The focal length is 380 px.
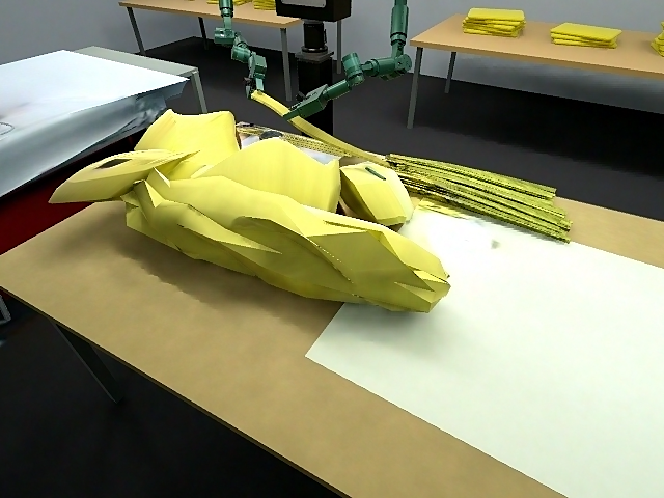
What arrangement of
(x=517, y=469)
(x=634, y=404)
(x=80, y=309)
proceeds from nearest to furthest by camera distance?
(x=517, y=469), (x=634, y=404), (x=80, y=309)

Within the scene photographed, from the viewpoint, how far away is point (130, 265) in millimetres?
1153

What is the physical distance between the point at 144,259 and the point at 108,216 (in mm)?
307

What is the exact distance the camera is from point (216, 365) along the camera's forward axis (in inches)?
35.21

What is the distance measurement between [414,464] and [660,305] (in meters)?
0.81

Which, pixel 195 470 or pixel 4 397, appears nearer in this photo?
pixel 195 470

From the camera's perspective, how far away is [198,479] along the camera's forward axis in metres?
1.39

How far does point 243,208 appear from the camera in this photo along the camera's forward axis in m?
1.03

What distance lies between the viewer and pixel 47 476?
139.9 cm

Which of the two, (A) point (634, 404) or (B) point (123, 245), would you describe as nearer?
(A) point (634, 404)

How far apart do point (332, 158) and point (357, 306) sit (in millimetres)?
816

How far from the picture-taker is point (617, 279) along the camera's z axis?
3.577ft

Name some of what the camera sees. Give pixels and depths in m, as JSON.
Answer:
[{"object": "yellow bag", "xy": [379, 188], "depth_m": 1.195}]

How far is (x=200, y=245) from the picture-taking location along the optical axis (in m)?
1.08

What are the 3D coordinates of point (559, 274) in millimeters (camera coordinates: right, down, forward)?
(657, 73, 1108)

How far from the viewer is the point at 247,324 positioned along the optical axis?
0.98 metres

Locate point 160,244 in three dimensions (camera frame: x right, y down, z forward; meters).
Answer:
(-0.547, -0.015, 1.224)

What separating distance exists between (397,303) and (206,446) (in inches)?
40.98
